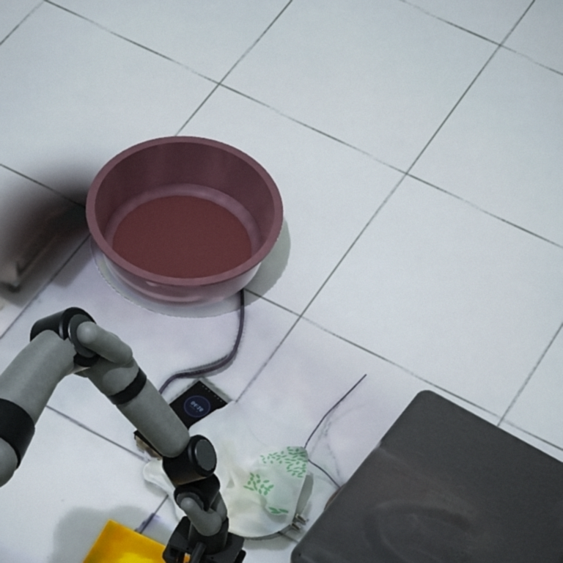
Relative to the camera, the black phone seen at (204, 405) sits at a depth of 354 centimetres.
Measured in 3D, the distance from the pink tub seen at (188, 200) to the point at (245, 233) is 13 centimetres.
From the lens, the pink tub seen at (188, 200) is about 384 centimetres away.
The point at (466, 456) lies at roughly 341 centimetres from the camera.
Going straight from the black phone seen at (204, 405) to the dark thin curved cord seen at (188, 374) covers 7 centimetres.
From where the picture was taken, the point at (396, 521) is about 332 centimetres away.
The distance between the lens and the dark thin curved cord seen at (188, 374) is 359 centimetres.
